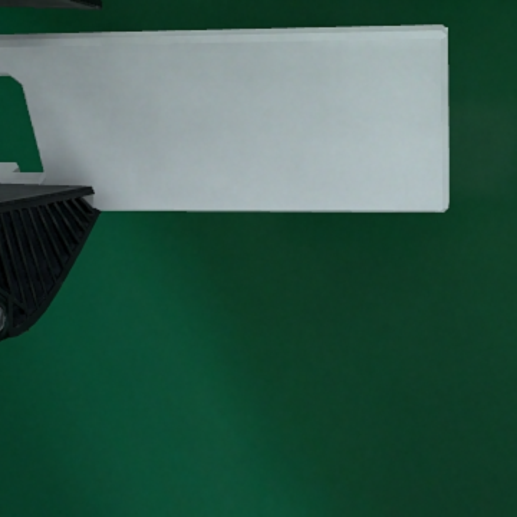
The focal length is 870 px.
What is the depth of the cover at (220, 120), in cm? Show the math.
True size ≈ 8.5 cm
Edges: (31, 122), (448, 118)
Size in pixels = √((448 - 31)² + (122 - 118)²) = 417 px
Distance from the camera = focal length · true size / size in pixels = 870 · 8.5 / 417 = 17.7 cm
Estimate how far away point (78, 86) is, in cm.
17.4
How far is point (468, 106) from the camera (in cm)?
24.2
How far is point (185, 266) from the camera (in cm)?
26.9
